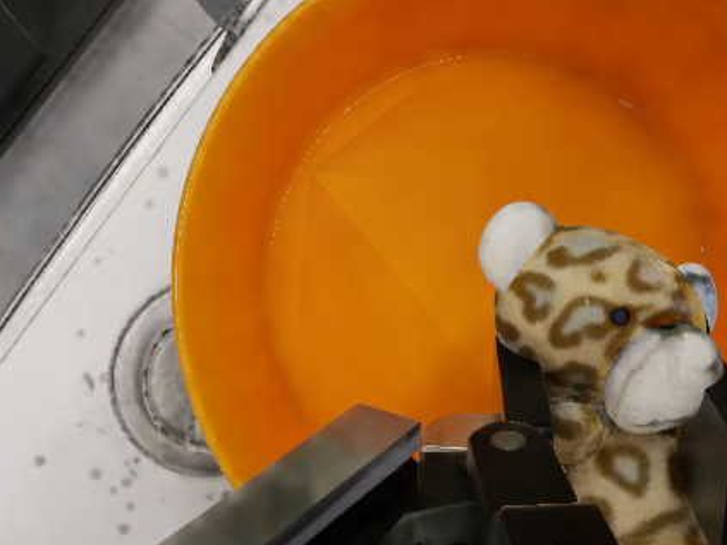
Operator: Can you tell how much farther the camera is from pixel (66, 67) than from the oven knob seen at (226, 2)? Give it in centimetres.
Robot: 45.0cm
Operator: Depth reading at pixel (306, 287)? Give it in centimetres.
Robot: 24.0cm
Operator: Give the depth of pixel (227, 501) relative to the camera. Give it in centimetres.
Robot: 10.2cm
